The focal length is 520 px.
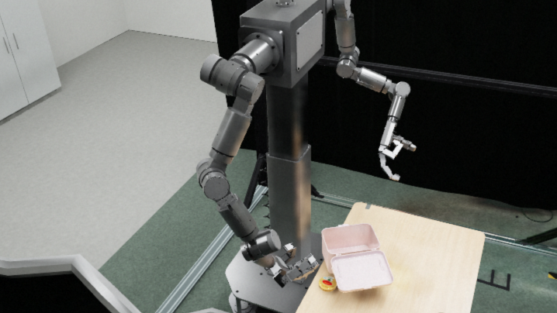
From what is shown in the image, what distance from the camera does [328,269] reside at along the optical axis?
84.00 inches

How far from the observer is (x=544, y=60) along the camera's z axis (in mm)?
2709

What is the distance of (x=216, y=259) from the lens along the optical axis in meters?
3.032

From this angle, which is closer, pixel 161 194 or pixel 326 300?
pixel 326 300

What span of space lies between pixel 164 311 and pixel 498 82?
2045mm

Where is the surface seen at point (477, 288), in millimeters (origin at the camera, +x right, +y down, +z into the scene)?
(1058, 704, 2789)

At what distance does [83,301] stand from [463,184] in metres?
3.085

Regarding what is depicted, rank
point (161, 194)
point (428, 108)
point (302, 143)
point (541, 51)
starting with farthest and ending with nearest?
point (161, 194) > point (428, 108) > point (541, 51) > point (302, 143)

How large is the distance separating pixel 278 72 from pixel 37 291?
1.113 meters

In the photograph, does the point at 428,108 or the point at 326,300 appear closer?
the point at 326,300

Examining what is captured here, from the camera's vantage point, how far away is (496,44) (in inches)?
108.84

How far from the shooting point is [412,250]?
2.237 meters

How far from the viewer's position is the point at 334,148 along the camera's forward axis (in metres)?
3.688

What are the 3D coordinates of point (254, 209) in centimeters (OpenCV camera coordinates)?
(-15.9, 34.5, 340.5)

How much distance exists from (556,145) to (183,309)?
2254 millimetres

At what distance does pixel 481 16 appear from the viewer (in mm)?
2687

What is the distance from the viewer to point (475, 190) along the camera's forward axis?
11.167 feet
